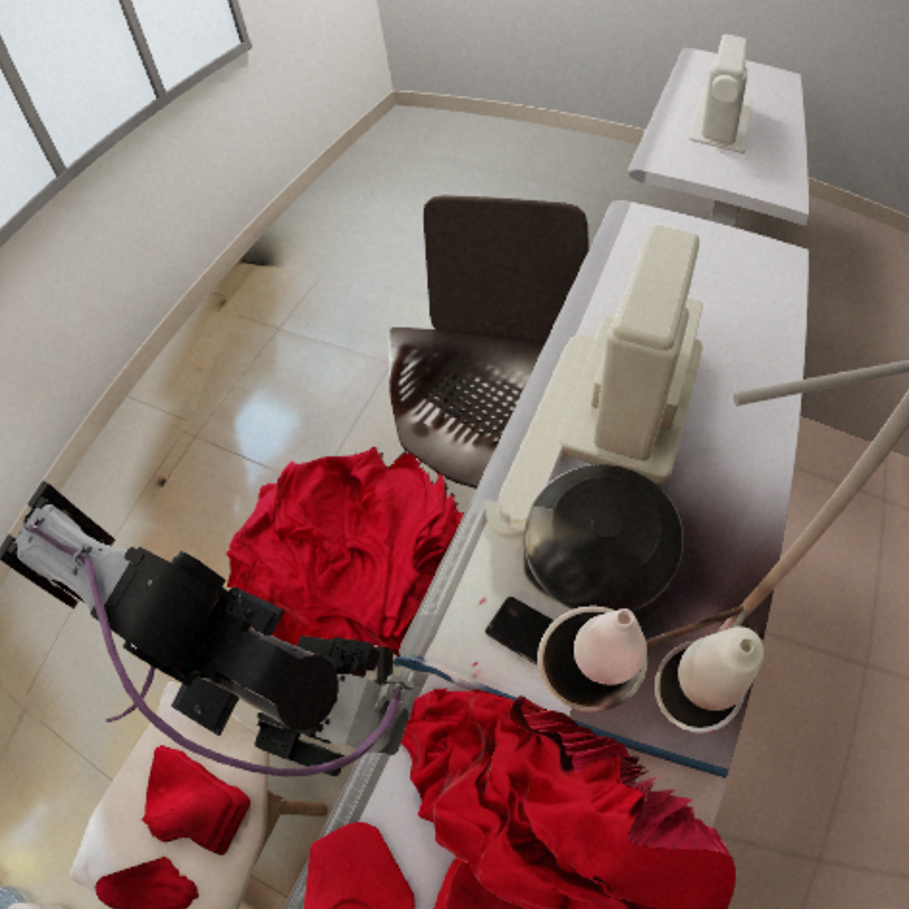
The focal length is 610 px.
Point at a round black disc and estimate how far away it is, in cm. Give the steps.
Location: (617, 565)
Edge pixels: (525, 535), (683, 540)
Apparent span = √((683 − 525)² + (540 − 535)²) = 158 px
True span ≈ 23.7 cm
Depth = focal length × true span ÷ apparent span = 610 × 23.7 ÷ 158 = 91.5 cm
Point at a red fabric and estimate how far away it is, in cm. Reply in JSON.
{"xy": [355, 861], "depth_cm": 71.3}
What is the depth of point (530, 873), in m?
0.518
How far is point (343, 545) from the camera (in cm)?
119.2
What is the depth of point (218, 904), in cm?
89.7
